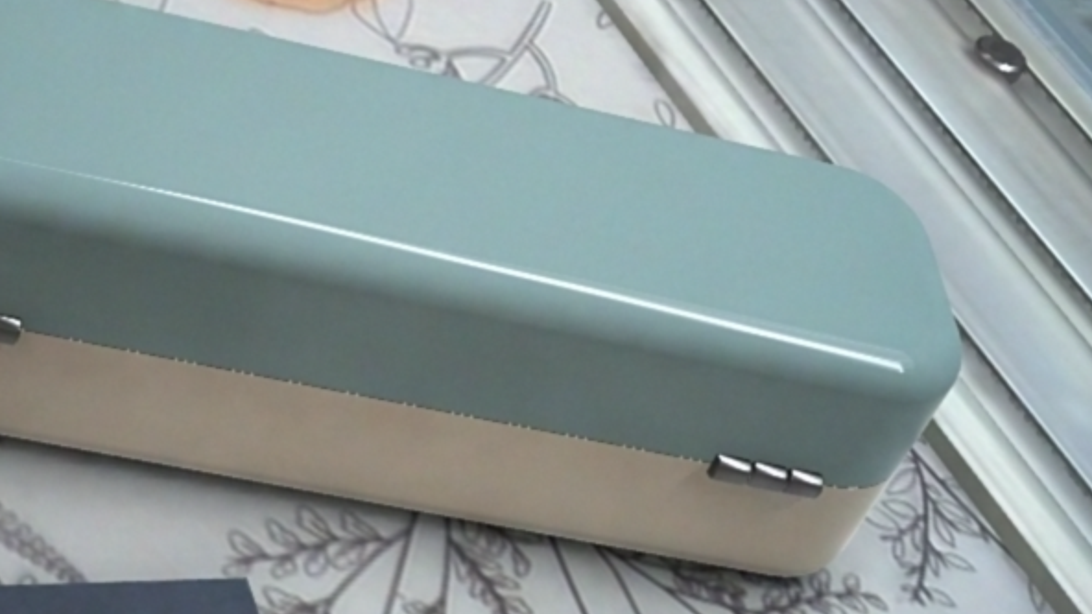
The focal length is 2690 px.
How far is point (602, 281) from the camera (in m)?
0.32
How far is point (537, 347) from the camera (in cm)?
32.2
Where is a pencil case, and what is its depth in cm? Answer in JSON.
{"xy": [495, 351], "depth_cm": 32.2}
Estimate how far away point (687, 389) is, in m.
0.33
